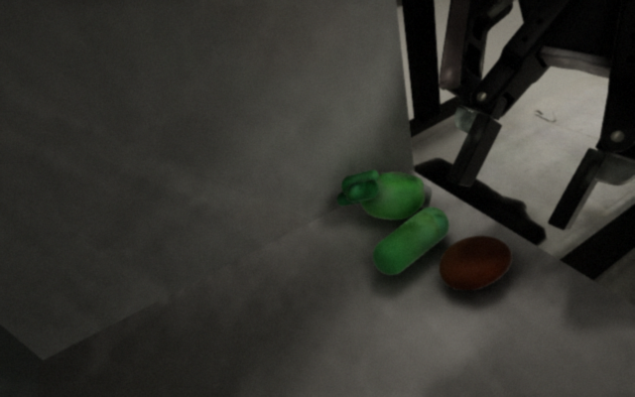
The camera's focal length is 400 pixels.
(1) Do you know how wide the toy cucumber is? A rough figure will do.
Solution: 2 centimetres
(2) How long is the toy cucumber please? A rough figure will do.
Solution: 5 centimetres
